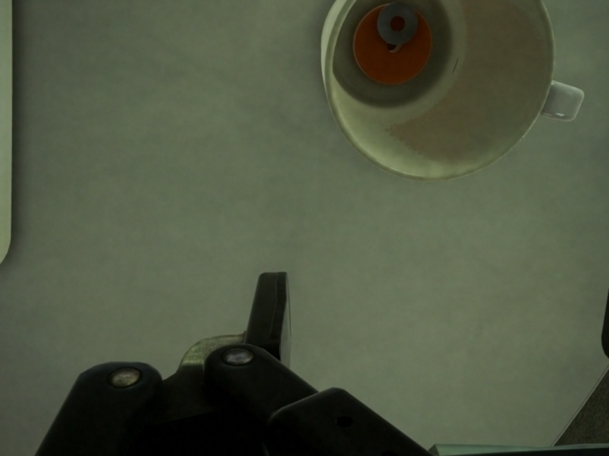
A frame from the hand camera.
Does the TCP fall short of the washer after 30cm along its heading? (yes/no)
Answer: No
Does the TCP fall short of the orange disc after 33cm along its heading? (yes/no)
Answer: No
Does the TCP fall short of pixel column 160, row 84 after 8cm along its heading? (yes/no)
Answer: Yes
